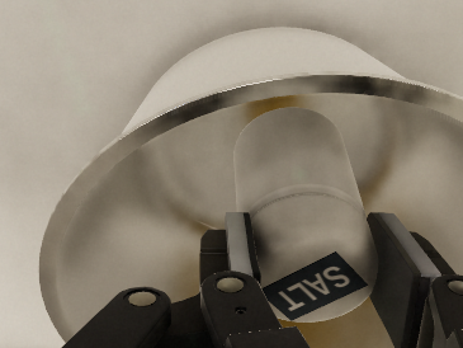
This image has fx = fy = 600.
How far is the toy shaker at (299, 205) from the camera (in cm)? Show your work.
Real size ≈ 6.6 cm
Edge pixels: (270, 110), (333, 317)
Size in the image = √((333 − 270)² + (317 − 110)²) = 216 px
Depth = focal length × real size / size in the image = 600 × 6.6 / 216 = 18.3 cm
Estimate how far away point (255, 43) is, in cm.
18.3
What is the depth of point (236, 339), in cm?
9.9
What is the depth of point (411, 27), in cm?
21.3
